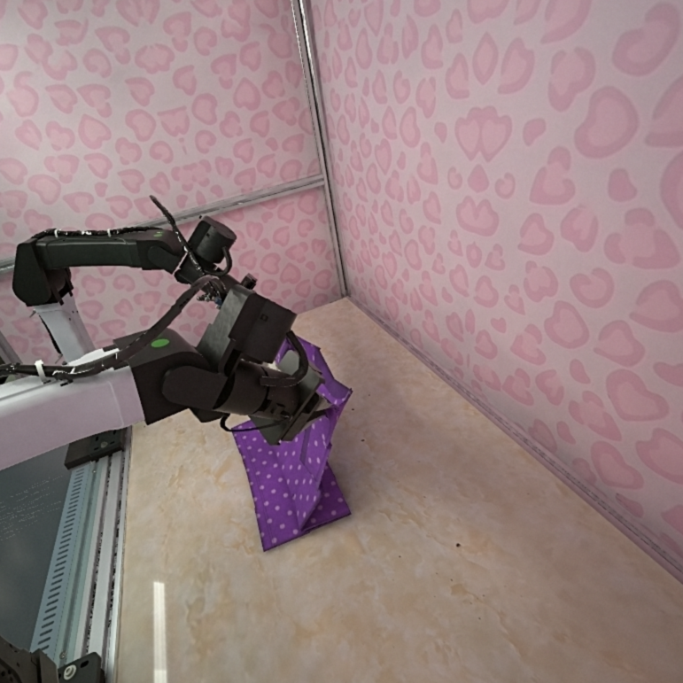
Is the point at (285, 444) or the point at (83, 179) the nearer one? Tell me briefly. Answer: Looks like the point at (285, 444).
How much distance lies between the point at (83, 179) and the point at (565, 598), point to point? Tell me briefly. Answer: Around 125.4 centimeters, point to point.
Which is nearer to the camera, would you say: the point at (148, 387) or the point at (162, 28)? Tell me briefly. Answer: The point at (148, 387) is closer to the camera.
Can you tell how much farther the camera is from the point at (565, 598) than from the point at (42, 671)? Tell me briefly. Answer: The point at (565, 598) is farther by 16.3 centimeters.
distance the point at (42, 671) and the point at (193, 424)
Tell me briefly. Answer: It's about 53.4 centimeters.
